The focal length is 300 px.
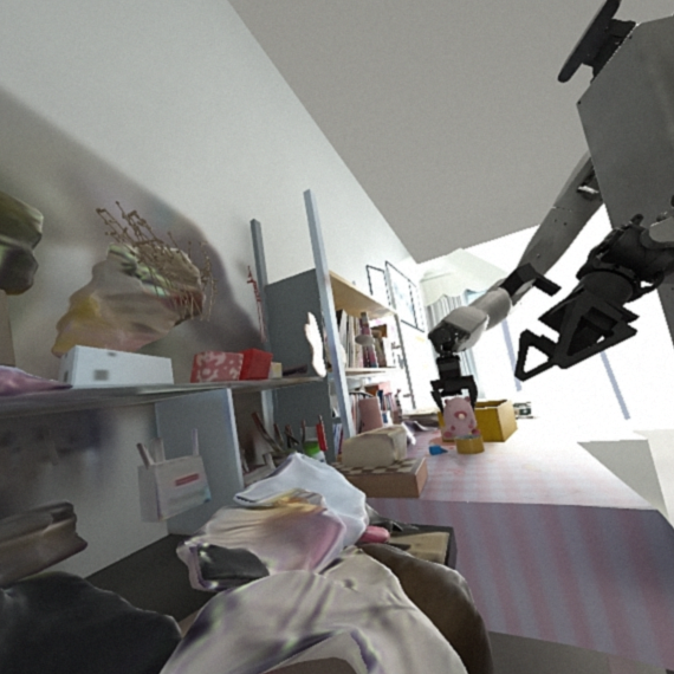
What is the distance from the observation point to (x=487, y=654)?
0.280 meters

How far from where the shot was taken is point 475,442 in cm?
93.2

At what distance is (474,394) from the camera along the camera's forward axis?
72.1 centimetres

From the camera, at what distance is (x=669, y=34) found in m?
0.683

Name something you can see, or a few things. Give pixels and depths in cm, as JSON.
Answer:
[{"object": "pink plush pig", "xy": [457, 412], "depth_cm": 69.0}, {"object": "pink patterned box", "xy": [213, 365], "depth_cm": 60.5}, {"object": "red box", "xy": [258, 367], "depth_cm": 70.4}, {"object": "tissue pack", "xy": [374, 446], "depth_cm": 77.0}]

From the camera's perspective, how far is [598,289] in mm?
396

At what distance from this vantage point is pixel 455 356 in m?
0.786

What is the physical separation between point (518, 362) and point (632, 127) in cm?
69.0

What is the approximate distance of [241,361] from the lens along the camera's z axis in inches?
26.38

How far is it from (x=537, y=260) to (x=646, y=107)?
43.2 centimetres

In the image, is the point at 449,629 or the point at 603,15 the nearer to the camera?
the point at 449,629

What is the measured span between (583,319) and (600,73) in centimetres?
81.7

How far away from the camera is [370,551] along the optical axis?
14.56 inches

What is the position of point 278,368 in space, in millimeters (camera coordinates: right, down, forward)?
(-156, 93, 789)

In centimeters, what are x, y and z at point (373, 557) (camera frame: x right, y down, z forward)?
(4.4, 27.7, 35.8)

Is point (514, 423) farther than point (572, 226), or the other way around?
point (514, 423)

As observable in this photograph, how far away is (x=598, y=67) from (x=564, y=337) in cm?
87.2

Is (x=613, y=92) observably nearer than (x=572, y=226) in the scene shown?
Yes
